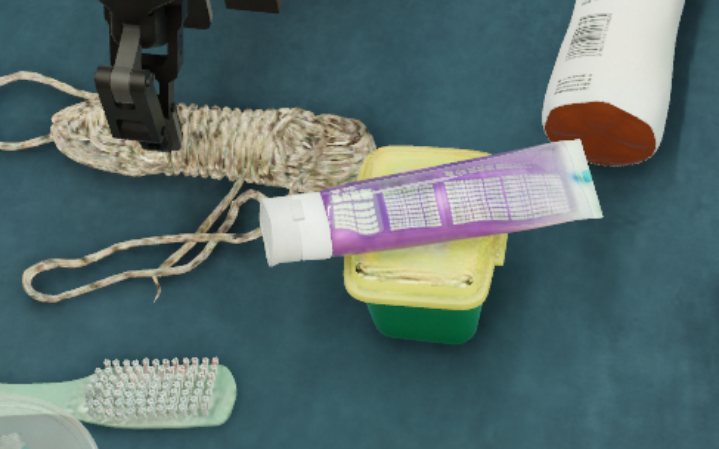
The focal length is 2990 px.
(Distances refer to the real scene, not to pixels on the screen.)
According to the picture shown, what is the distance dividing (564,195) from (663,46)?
0.432 ft

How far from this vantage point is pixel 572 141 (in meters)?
1.49

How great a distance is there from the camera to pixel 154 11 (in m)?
1.42

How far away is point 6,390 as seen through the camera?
5.025 ft

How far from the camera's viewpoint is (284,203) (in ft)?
4.77

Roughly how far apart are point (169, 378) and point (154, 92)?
16.5 centimetres

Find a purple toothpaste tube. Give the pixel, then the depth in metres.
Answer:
(431,192), 1.458 metres

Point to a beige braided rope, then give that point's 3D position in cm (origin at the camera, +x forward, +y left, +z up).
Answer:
(338, 148), at (155.4, 1.1, 4.0)

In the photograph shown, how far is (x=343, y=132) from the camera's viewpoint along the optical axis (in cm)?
156.2

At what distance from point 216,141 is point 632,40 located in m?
0.22

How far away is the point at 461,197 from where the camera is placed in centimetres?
145.9

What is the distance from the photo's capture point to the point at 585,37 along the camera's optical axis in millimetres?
1549

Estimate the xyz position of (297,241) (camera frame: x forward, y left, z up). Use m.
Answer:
(1.449, 0.030, -0.008)

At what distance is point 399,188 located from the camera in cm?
145.9

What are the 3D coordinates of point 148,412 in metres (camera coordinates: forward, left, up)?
(1.519, 0.107, -0.095)
